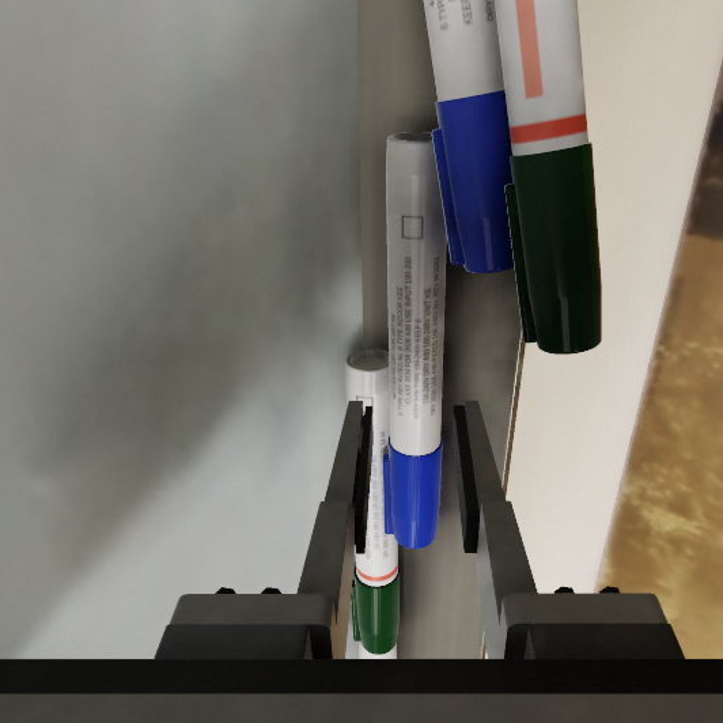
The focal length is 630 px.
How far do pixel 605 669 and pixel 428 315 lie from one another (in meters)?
0.103

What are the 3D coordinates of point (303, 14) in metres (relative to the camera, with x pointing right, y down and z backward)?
(-0.013, -0.082, -0.148)

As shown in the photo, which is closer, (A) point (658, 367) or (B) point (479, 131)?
(B) point (479, 131)

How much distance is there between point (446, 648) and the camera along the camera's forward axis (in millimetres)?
262

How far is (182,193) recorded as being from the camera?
5.34 inches

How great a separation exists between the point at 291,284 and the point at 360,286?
0.113 feet

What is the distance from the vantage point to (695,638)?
1.182 meters

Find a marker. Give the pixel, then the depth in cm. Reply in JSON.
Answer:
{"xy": [416, 162], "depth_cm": 15.4}

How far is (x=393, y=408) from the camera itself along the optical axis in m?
0.195

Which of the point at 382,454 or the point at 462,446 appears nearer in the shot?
the point at 462,446

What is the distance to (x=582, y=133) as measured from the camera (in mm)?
128

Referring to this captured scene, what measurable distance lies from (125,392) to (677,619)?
1332mm

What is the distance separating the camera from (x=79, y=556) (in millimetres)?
142

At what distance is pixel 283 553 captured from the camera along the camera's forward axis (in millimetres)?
211

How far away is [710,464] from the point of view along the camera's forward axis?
1.013 meters

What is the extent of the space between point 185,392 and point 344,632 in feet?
0.215

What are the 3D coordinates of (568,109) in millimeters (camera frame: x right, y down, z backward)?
(42, -52, -125)

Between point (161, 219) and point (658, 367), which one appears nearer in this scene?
point (161, 219)
